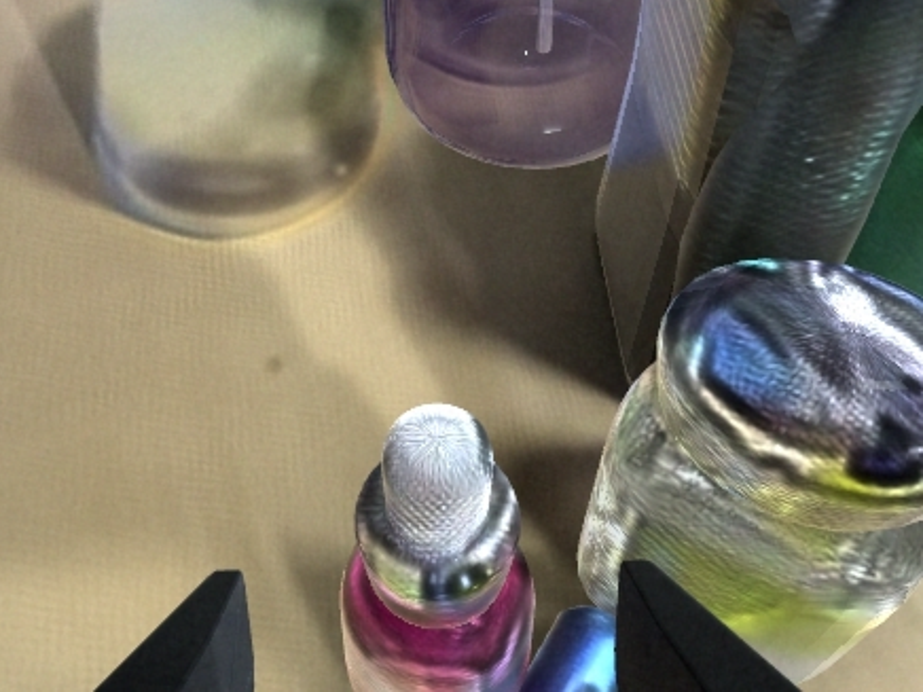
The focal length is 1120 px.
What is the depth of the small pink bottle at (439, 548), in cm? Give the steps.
Real size ≈ 2.2 cm
Endpoints: (354, 548), (520, 548)
Size in the image = 520 - 354 = 166 px
Depth = focal length · real size / size in the image = 1120 · 2.2 / 166 = 14.8 cm
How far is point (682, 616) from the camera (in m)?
0.094
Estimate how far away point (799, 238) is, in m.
0.176
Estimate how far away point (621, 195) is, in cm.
22.7
